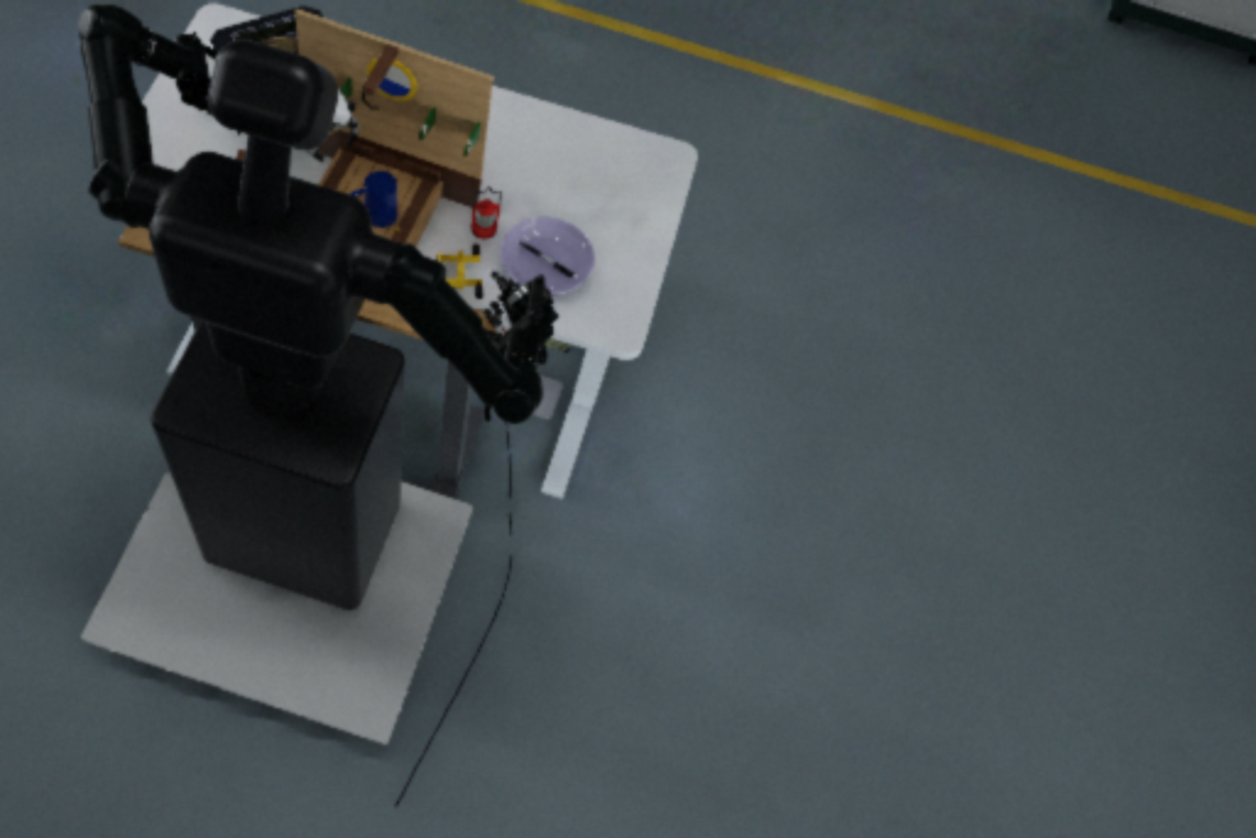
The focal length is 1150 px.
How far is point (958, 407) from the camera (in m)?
3.213
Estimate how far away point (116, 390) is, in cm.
298.4
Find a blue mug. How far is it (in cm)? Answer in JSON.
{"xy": [385, 199], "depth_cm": 227.6}
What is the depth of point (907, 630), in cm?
289.1
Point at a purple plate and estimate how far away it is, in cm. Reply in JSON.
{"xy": [525, 268], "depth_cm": 239.9}
